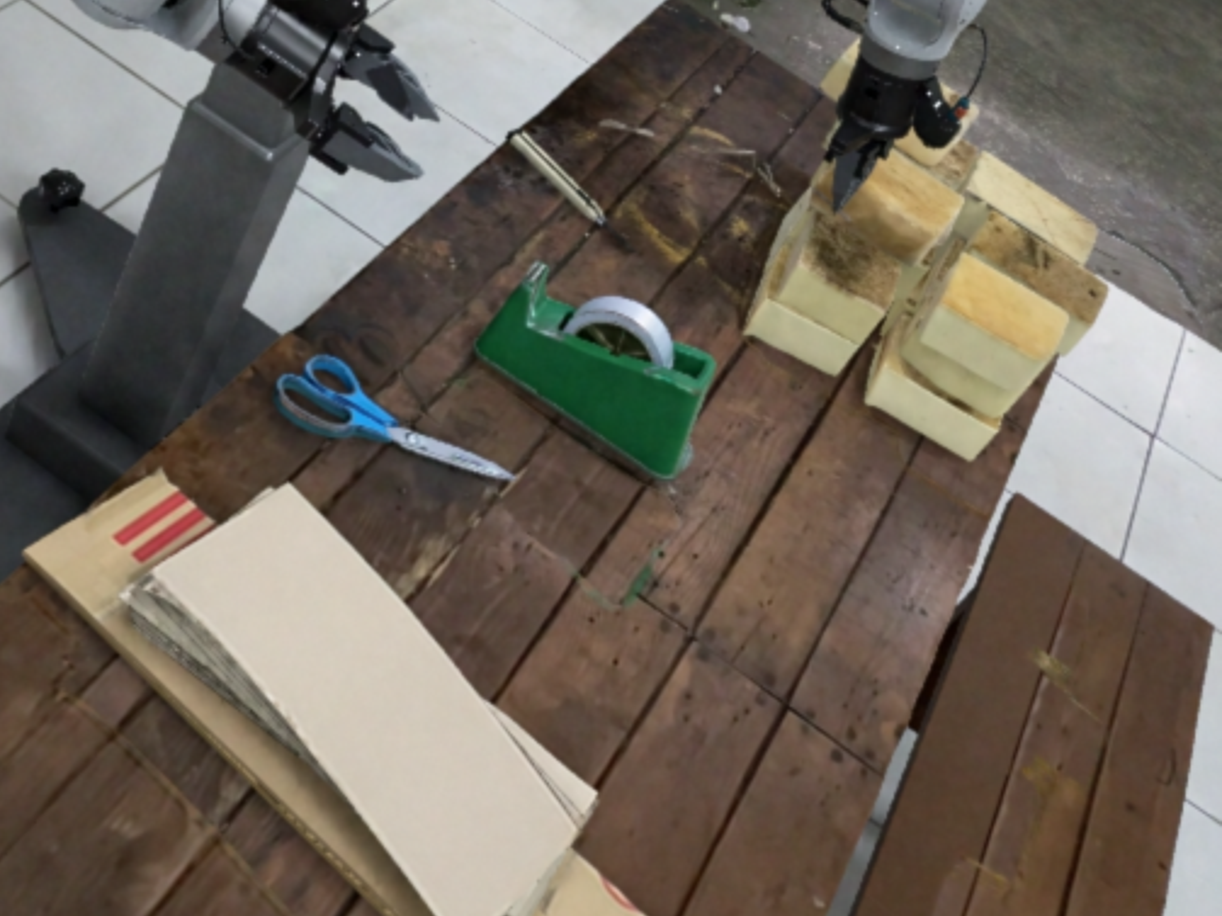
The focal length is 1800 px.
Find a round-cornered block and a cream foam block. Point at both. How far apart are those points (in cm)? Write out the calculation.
Round-cornered block: at (985, 307), depth ≈ 170.0 cm
Cream foam block: at (834, 280), depth ≈ 172.7 cm
Gap in the image plane ≈ 13.9 cm
Depth gap = 172.7 − 170.0 = 2.7 cm
Distance = √(gap in the image plane² + depth gap²) = √(13.9² + 2.7²) = 14.2 cm
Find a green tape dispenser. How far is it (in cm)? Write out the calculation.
Position in the image: (572, 372)
Edge pixels: (505, 298), (694, 424)
Size in pixels = √((694 − 505)² + (424 − 298)²) = 227 px
Real size ≈ 19.4 cm
Distance from the camera = focal length × real size / size in pixels = 1800 × 19.4 / 227 = 153.8 cm
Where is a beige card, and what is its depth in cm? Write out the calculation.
Position in the image: (455, 851)
Edge pixels: (224, 522), (526, 891)
Size in pixels = √((526 − 224)² + (891 − 522)²) = 477 px
Real size ≈ 32.1 cm
Distance from the camera = focal length × real size / size in pixels = 1800 × 32.1 / 477 = 121.1 cm
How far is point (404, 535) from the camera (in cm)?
141.7
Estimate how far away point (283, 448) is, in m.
1.44
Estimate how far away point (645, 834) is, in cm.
129.5
